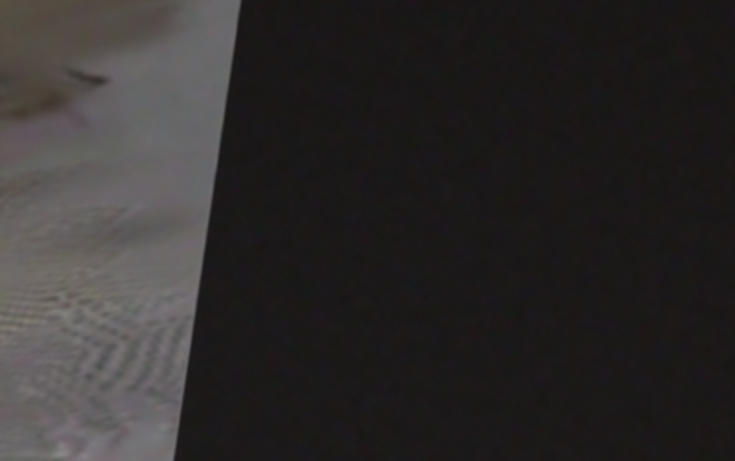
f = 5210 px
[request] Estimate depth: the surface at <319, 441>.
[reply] about 23.0in
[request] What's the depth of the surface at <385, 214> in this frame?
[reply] about 23.6in
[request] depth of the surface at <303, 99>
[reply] about 24.0in
